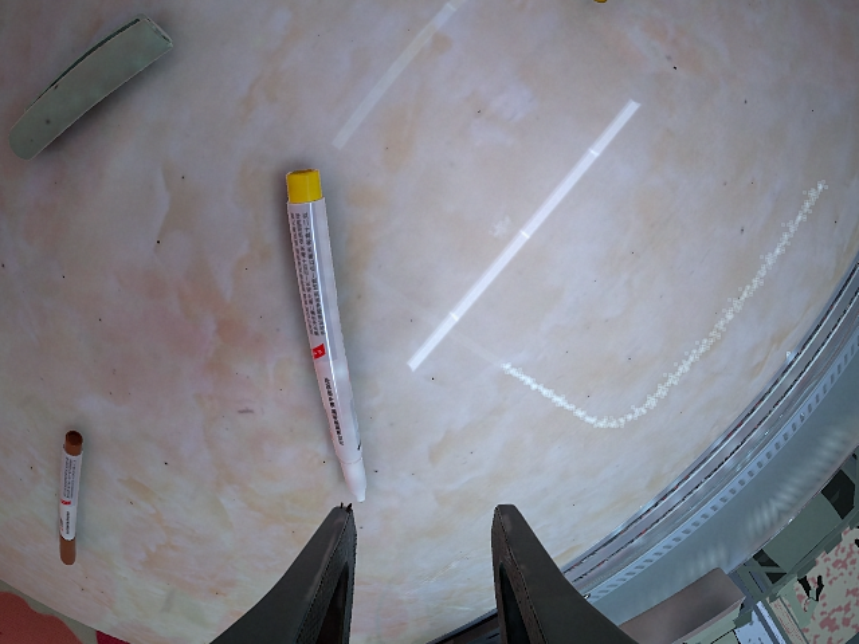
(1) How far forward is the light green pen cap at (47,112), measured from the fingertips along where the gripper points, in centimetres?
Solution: 1.8cm
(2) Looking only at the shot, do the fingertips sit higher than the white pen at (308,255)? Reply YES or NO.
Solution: NO
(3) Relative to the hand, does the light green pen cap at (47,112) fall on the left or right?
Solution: Left
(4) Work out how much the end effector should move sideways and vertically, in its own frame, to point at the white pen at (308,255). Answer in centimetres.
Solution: Left 3.0cm; up 5.8cm
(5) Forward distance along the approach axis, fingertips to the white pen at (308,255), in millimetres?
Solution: 36mm
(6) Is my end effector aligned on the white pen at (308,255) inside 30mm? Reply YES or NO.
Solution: NO
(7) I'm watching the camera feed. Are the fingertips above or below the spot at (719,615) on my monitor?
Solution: Above
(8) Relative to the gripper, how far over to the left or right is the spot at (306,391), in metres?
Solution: Left 0.040m
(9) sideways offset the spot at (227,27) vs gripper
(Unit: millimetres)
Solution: Left 50mm
